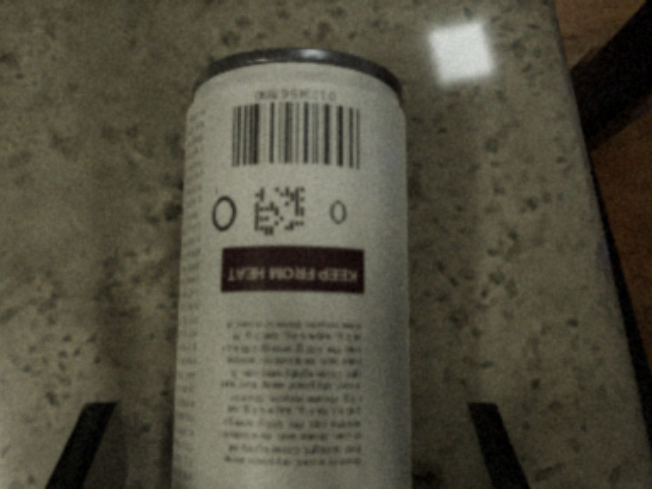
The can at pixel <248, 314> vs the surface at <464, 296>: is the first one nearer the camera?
yes

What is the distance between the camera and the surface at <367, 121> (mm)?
144 mm

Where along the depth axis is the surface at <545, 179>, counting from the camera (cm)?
19.3 cm

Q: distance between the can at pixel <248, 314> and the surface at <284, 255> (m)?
0.014 m

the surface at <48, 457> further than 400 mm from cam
no

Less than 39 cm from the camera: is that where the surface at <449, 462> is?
yes

